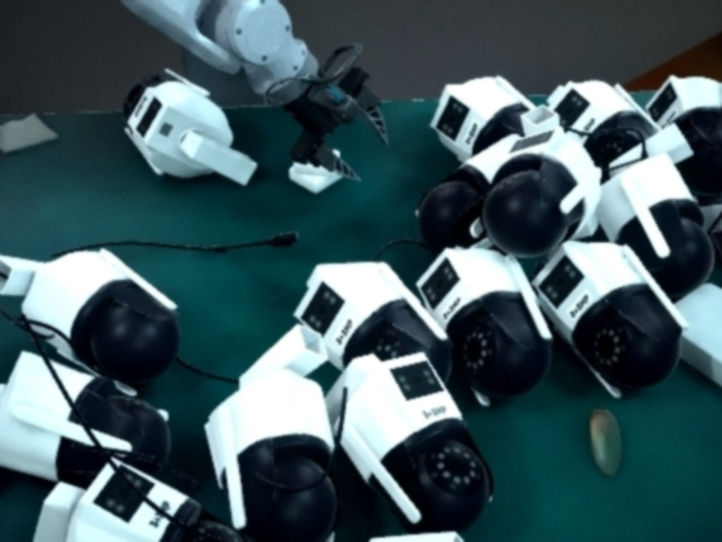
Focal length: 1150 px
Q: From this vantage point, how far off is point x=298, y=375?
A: 1.2 meters
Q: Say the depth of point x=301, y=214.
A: 1.5 meters
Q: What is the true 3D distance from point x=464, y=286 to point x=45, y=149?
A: 0.7 meters
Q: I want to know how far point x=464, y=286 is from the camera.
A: 1.3 meters
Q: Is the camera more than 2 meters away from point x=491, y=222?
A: No
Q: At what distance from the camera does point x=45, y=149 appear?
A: 1.6 meters
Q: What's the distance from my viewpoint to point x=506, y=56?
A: 3.3 meters
